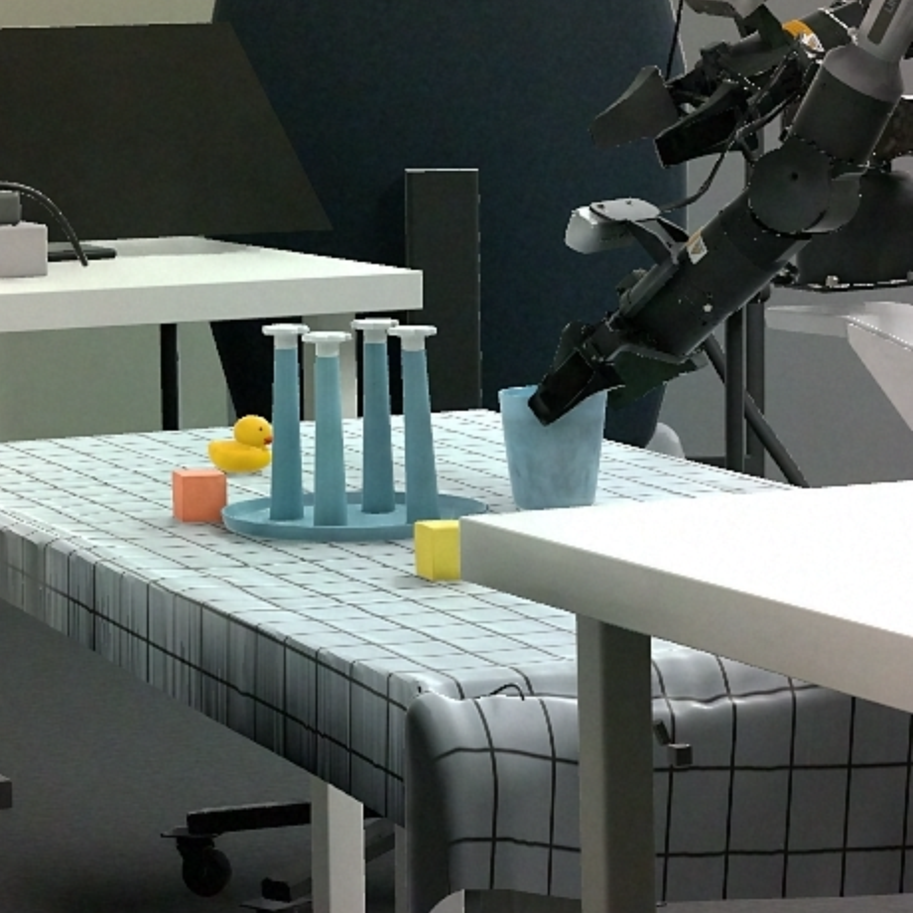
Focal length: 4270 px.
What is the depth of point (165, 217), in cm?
400.9
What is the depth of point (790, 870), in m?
2.377
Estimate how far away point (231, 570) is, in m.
2.729
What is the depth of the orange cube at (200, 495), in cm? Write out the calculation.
True size ≈ 3.7 cm
Edges: (173, 495), (225, 495)
Size in pixels = 225 - 173 = 52 px
Depth = focal length * true size / size in pixels = 4270 * 3.7 / 52 = 303.8 cm
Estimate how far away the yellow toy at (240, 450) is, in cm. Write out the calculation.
True size ≈ 3.9 cm
Edges: (240, 421), (240, 472)
Size in pixels = 472 - 421 = 51 px
Depth = focal length * true size / size in pixels = 4270 * 3.9 / 51 = 326.5 cm
